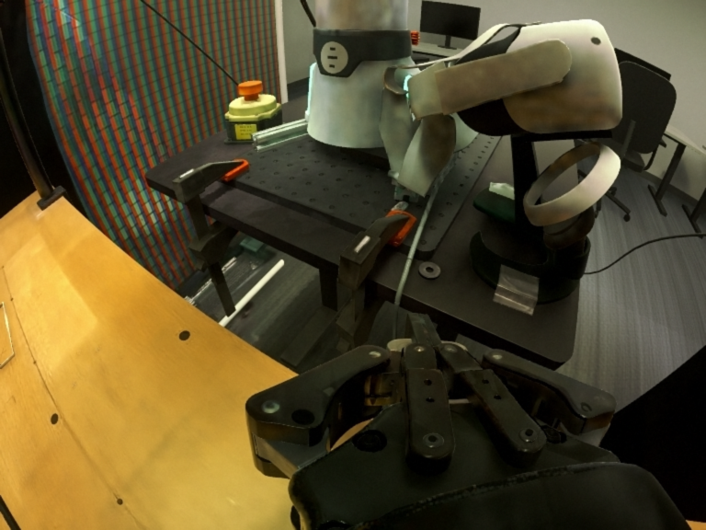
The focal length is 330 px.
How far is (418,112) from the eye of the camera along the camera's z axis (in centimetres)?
21.0

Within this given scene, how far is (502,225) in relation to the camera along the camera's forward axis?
0.335 meters

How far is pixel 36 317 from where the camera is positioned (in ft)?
0.690

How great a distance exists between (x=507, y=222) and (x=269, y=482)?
1.080 feet

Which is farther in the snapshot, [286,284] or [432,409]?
[286,284]

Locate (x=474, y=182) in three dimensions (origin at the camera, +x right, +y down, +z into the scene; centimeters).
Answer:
(15.2, -10.3, 37.8)

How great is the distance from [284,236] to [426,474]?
27.8cm

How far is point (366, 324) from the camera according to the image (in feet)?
1.033

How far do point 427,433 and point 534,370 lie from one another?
6.0cm

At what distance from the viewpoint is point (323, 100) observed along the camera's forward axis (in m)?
0.356

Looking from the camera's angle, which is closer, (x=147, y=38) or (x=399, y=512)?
(x=399, y=512)

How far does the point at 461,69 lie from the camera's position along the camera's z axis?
178mm

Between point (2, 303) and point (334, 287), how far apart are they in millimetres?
934

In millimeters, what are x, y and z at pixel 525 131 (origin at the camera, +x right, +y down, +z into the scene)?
(127, -99, 203)

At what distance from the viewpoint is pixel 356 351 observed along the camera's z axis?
0.118 metres

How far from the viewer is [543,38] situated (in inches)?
6.12

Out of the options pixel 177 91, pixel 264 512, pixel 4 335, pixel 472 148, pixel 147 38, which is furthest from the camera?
pixel 177 91
